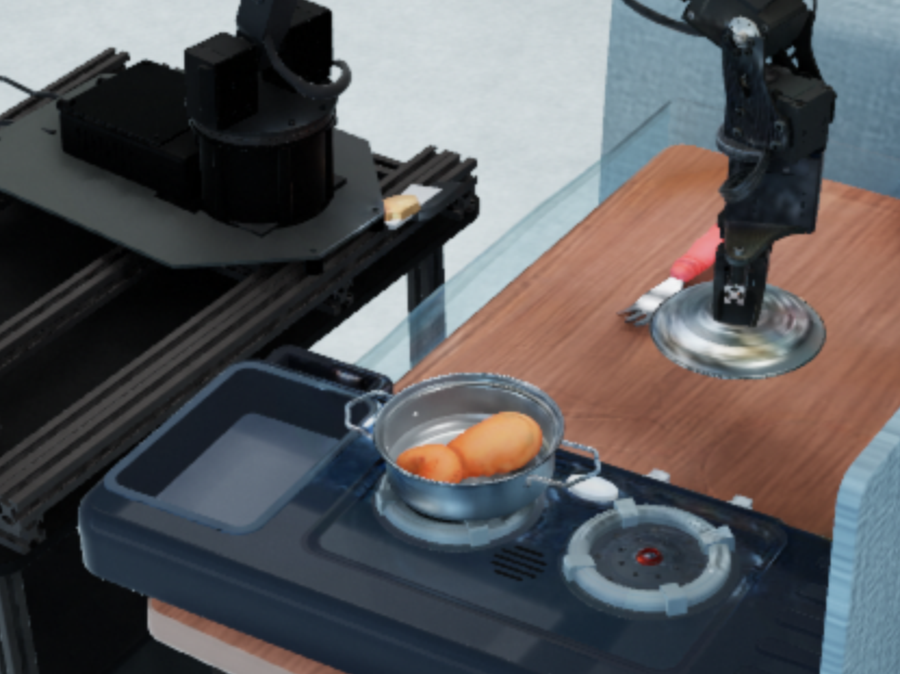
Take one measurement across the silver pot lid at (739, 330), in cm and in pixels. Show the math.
Real size ≈ 9.5 cm
Edge pixels: (648, 327), (825, 334)
Size in the image = √((825 − 648)² + (334 − 327)²) = 177 px
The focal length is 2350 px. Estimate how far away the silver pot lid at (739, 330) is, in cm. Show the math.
Distance = focal length × real size ÷ size in the image = 2350 × 9.5 ÷ 177 = 126.1 cm
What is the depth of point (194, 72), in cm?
148.1
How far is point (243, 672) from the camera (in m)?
1.254
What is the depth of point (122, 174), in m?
1.591
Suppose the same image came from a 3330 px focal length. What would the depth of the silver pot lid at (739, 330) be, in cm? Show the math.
Distance = focal length × real size ÷ size in the image = 3330 × 9.5 ÷ 177 = 178.7 cm
